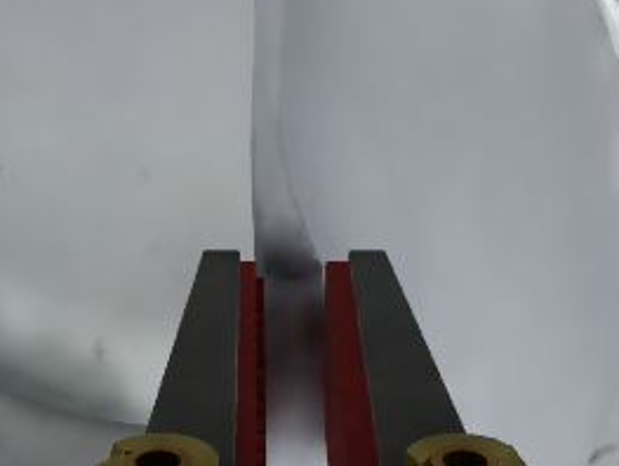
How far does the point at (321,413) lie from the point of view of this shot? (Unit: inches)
8.0
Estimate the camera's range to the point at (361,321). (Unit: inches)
7.3
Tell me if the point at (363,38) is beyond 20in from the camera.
nope
